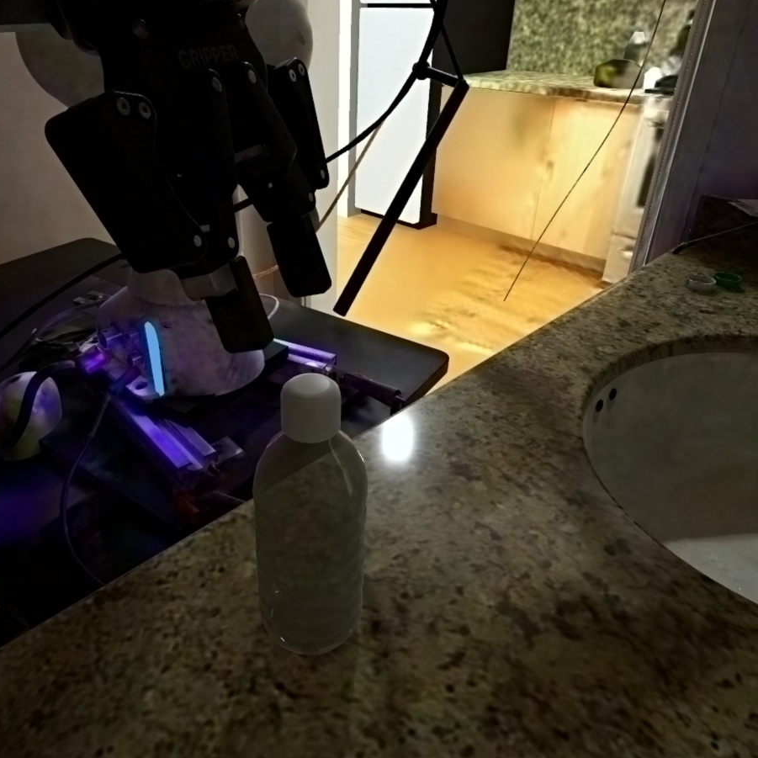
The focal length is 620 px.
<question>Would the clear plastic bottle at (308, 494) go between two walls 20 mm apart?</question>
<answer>no</answer>
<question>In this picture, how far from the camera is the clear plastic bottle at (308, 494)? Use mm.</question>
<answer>286</answer>
